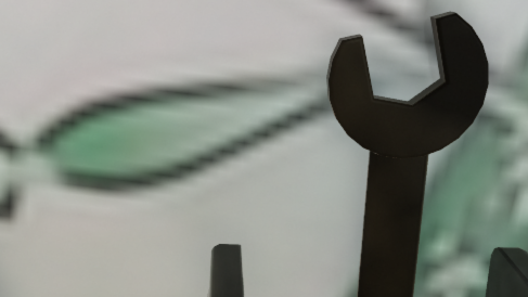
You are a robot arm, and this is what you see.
The off-center distance of the black open-ended wrench near (432,116) from the gripper centerline is 1.4 centimetres to the right.
Depth-wise, along the approach, the black open-ended wrench near (432,116) lies in front of the fingers by 0.8 centimetres.
The spot at pixel (347,49) lies ahead of the gripper tips, along the gripper axis, by 0.9 centimetres.
With respect to the gripper tips, the lateral displacement of the spot at pixel (347,49) is 0.5 centimetres to the left.
